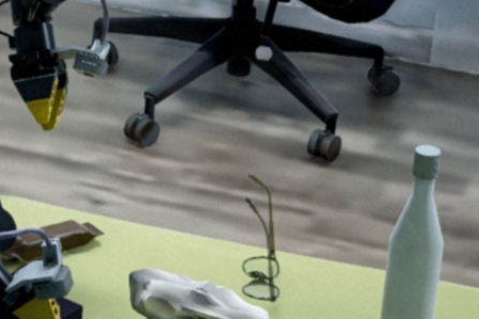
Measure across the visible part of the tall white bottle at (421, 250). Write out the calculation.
True size: about 7.1 cm
Edge pixels: (388, 246), (442, 253)
Size in pixels = sqrt((442 - 388)^2 + (253 - 246)^2) = 54 px
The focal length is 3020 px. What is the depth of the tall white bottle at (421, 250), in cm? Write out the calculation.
Depth = focal length * true size / size in pixels = 3020 * 7.1 / 54 = 397.1 cm
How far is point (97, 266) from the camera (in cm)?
431.1
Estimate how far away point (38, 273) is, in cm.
372.5
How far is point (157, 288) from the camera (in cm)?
398.8
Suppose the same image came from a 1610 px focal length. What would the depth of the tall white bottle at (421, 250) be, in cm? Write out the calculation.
Depth = focal length * true size / size in pixels = 1610 * 7.1 / 54 = 211.7 cm
